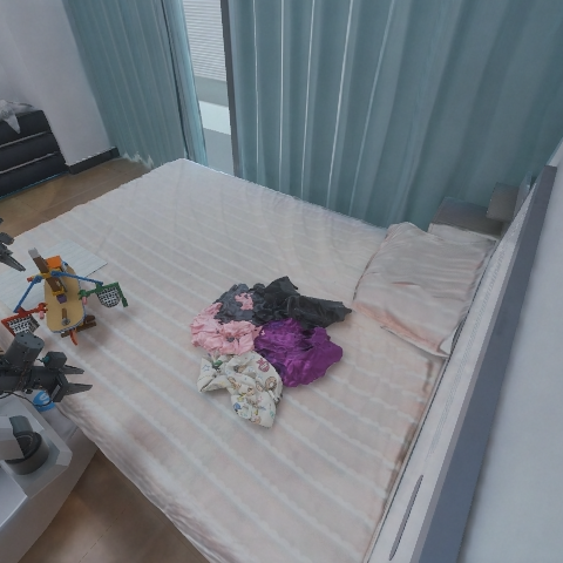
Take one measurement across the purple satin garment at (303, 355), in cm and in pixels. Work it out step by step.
Real size ≈ 26.3 cm
Endpoints: (271, 320), (323, 377)
Size in pixels = sqrt((323 - 271)^2 + (377 - 320)^2) = 77 px
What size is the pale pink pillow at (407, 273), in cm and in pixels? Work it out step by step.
Real size ≈ 41.3 cm
Endpoints: (370, 258), (471, 300)
Size in pixels = sqrt((471 - 370)^2 + (300 - 258)^2) = 109 px
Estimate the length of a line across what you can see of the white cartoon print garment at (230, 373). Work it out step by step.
Real size ≈ 29.5 cm
Endpoints: (203, 357), (279, 402)
Size in pixels = sqrt((279 - 203)^2 + (402 - 357)^2) = 88 px
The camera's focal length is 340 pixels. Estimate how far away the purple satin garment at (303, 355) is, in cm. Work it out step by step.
Depth = focal length * real size / size in pixels = 340 * 26.3 / 77 = 116.1 cm
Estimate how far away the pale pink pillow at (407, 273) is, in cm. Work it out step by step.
Depth = focal length * real size / size in pixels = 340 * 41.3 / 109 = 128.8 cm
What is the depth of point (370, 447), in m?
0.955
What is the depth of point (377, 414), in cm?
102.1
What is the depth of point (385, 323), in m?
1.247
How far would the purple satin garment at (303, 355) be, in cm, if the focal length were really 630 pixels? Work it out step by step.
Depth = focal length * real size / size in pixels = 630 * 26.3 / 77 = 215.2 cm
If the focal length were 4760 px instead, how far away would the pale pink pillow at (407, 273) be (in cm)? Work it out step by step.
Depth = focal length * real size / size in pixels = 4760 * 41.3 / 109 = 1803.6 cm
